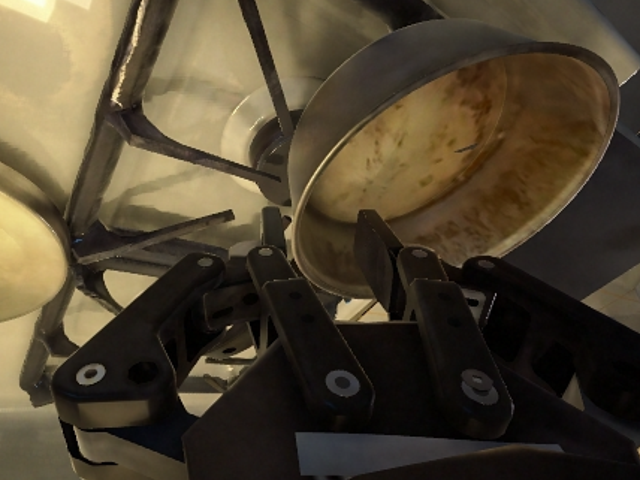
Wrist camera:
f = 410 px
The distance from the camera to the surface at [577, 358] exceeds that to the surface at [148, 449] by 0.03m.
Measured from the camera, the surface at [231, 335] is 0.27m away.
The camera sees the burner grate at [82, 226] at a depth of 0.25m.
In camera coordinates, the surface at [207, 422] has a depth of 0.07m.
